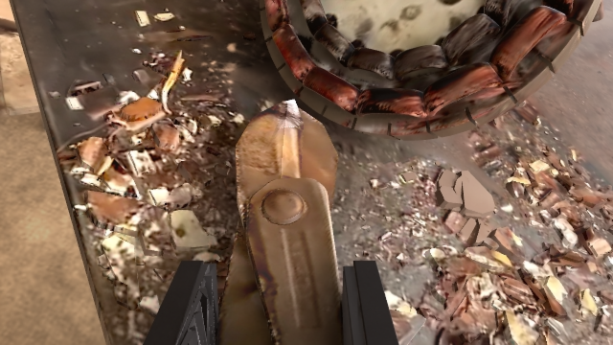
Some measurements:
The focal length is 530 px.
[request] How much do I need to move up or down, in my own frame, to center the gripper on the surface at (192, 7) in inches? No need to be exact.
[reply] 3 in up.
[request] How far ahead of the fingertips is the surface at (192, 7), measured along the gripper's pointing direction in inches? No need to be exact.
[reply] Around 7 in forward.
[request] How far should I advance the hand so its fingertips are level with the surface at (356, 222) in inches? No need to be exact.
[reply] That'd be 3 in.
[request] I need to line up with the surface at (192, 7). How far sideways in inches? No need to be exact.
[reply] Around 2 in to the left.
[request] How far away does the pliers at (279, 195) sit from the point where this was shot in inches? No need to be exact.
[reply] Around 7 in.
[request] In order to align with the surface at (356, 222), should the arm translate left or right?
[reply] The answer is right.
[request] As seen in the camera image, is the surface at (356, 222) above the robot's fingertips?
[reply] Yes.
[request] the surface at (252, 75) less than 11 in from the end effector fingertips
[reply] yes
